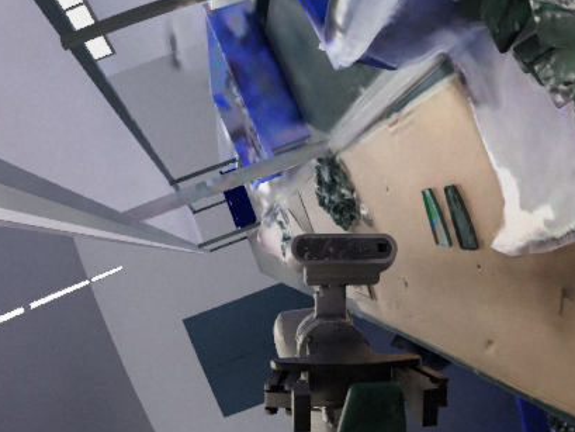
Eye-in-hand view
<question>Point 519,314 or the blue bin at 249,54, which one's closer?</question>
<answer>Going with point 519,314.</answer>
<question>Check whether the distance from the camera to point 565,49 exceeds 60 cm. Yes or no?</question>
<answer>No</answer>
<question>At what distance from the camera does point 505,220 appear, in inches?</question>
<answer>The depth is 16.0 in.</answer>
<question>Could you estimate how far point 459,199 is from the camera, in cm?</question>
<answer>I'd say 47.9 cm.</answer>
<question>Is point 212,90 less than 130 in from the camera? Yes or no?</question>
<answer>Yes</answer>
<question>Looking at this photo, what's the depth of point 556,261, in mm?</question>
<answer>It's roughly 354 mm from the lens.</answer>
